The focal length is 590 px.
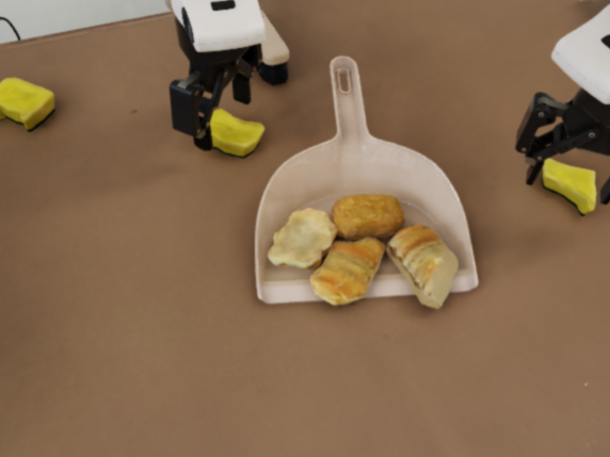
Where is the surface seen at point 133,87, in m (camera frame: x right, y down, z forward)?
(-0.227, -0.187, 0.779)

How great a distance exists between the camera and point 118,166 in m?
0.695

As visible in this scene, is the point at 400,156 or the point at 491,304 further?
the point at 400,156

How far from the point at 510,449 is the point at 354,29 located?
0.627m

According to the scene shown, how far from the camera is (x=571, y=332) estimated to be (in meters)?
0.585

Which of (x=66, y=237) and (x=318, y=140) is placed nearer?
(x=66, y=237)

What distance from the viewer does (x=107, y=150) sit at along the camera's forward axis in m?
0.709

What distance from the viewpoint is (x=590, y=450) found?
0.517 metres

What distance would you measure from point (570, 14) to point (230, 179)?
0.648m

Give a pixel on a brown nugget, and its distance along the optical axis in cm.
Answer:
(359, 224), 61.2 cm

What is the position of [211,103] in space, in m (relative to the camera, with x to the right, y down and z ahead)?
(-0.099, -0.133, 0.620)

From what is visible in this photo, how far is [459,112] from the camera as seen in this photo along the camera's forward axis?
77.7 cm

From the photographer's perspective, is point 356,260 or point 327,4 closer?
point 356,260

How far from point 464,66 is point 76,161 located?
544 mm

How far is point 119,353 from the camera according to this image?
0.557 meters

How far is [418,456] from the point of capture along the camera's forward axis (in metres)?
0.510

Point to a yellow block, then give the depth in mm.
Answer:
[580,189], 673 mm

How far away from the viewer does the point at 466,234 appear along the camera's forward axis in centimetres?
62.2

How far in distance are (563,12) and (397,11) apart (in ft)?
0.920
